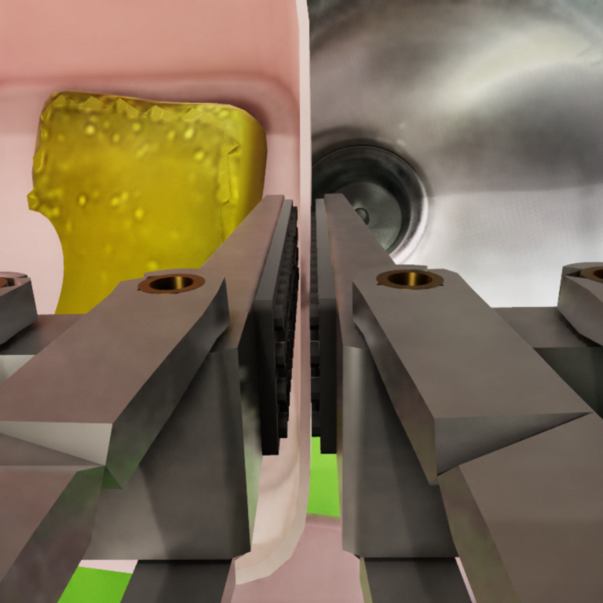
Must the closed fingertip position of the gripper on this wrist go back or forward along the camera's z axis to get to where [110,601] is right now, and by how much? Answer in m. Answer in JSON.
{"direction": "forward", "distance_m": 0.095}

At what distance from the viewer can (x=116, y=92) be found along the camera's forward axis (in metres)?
0.176

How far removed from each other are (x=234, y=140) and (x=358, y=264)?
0.304ft

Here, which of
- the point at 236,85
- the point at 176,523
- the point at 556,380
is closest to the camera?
the point at 556,380

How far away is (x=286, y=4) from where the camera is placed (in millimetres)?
132

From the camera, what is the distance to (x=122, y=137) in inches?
6.58

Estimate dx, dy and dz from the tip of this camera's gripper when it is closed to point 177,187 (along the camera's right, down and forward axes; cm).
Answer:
(-3.5, -1.8, 2.6)

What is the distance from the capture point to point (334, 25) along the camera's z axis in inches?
15.70

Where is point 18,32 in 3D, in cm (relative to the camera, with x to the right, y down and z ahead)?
(-8.0, -7.6, 16.0)

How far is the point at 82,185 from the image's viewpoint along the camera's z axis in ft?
0.565

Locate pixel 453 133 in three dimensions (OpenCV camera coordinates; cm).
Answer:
(10.2, -11.3, 38.0)

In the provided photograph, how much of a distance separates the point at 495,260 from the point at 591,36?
157 mm

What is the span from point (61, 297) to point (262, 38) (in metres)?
0.097

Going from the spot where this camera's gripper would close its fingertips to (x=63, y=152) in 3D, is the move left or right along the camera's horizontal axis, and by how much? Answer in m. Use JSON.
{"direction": "left", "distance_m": 0.074}

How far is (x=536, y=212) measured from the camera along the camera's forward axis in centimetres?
36.5

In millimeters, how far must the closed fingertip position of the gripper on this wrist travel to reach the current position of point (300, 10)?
51

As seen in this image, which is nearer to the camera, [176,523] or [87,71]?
[176,523]

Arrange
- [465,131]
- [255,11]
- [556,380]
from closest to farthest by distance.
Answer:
[556,380]
[255,11]
[465,131]

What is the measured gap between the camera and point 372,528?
0.175 feet

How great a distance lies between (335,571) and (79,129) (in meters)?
0.169

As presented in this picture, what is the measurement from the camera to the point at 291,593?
199mm

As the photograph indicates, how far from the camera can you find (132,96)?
6.90 inches

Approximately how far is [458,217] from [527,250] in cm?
4.8

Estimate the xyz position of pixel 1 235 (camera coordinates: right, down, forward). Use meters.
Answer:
(-0.095, -0.021, 0.179)

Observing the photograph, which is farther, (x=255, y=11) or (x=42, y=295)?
(x=42, y=295)

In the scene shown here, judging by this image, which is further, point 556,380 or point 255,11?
point 255,11

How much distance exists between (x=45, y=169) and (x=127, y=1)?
0.059 metres
